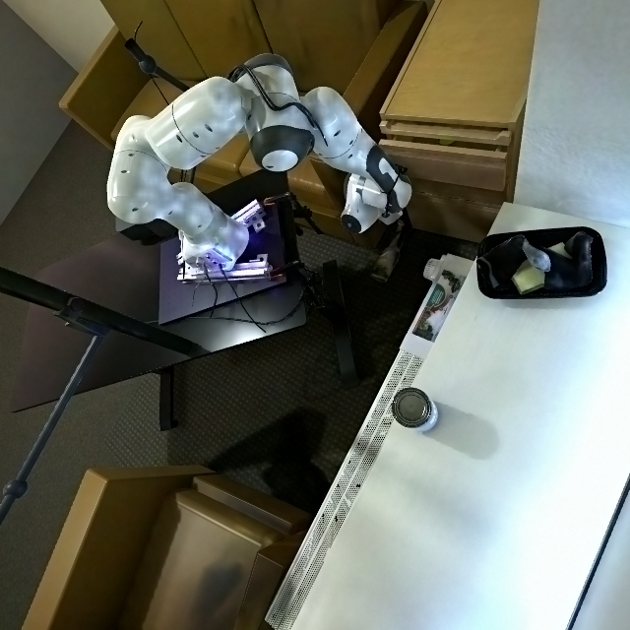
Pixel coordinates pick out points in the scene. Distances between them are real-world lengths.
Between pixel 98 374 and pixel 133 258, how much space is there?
0.430 meters

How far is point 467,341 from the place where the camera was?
2.647ft

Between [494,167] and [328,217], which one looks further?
[328,217]

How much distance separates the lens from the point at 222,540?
1.230 m

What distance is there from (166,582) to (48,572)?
0.350 m

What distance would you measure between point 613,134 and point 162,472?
5.239 ft

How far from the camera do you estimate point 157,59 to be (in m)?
2.202

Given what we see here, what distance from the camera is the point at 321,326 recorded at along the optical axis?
1.840 m

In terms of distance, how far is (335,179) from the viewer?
1.311 m

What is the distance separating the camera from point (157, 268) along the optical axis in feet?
4.340

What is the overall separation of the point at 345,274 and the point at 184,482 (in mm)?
1154

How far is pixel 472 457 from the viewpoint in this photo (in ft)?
2.403

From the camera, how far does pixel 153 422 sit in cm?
204.9

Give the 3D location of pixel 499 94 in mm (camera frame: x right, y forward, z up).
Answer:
(499, 1024, 595)

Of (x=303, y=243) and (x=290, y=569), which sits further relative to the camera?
(x=303, y=243)

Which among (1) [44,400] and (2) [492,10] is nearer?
(2) [492,10]

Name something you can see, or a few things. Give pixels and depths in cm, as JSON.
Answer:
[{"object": "cylindrical can", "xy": [406, 412], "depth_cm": 70.0}, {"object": "bottle", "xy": [389, 255], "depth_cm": 175.8}]

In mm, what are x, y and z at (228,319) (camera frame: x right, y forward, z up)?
(-254, 1115, -13)
